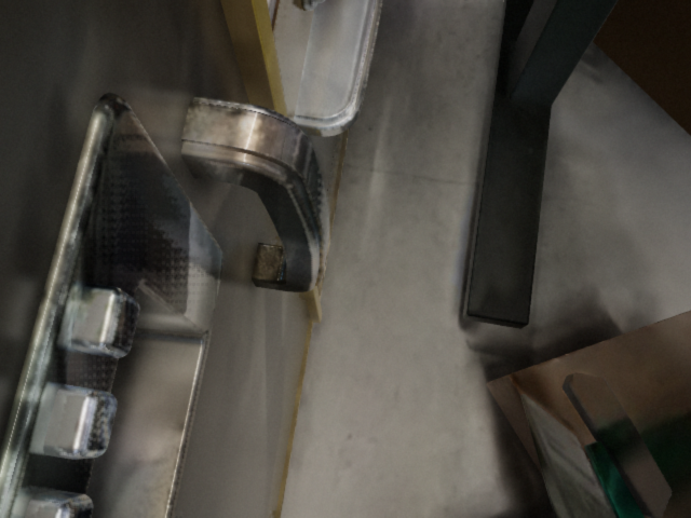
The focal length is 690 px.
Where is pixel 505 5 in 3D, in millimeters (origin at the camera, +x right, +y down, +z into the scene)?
(189, -298, 810)

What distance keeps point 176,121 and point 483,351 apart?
63.6 centimetres

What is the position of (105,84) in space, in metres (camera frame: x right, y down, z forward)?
(-0.044, -0.032, 0.127)

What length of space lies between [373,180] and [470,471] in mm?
342

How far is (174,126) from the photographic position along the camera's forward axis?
17.1 cm

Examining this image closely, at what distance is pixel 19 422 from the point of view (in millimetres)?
110

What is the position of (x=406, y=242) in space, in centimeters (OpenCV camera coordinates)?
(7.0, -1.9, 79.3)

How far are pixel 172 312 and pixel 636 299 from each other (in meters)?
0.699

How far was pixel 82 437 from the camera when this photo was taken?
117mm

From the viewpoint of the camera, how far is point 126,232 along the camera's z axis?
14.0 centimetres

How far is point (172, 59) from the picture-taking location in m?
0.162

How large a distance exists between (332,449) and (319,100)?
1.535ft

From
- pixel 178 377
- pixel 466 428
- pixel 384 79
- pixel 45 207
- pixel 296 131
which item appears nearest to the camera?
pixel 45 207

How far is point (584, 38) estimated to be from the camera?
0.643m

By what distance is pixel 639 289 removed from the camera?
2.558ft

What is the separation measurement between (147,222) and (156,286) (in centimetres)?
2.0

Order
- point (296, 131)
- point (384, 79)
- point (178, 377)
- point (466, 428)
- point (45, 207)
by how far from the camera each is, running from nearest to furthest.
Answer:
1. point (45, 207)
2. point (296, 131)
3. point (178, 377)
4. point (466, 428)
5. point (384, 79)

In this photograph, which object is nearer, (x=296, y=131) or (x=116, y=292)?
(x=116, y=292)

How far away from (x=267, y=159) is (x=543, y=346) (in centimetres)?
64.2

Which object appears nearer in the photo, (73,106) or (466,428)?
(73,106)

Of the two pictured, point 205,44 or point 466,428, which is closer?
point 205,44

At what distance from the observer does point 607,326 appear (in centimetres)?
76.9

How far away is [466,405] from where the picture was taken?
0.747 metres
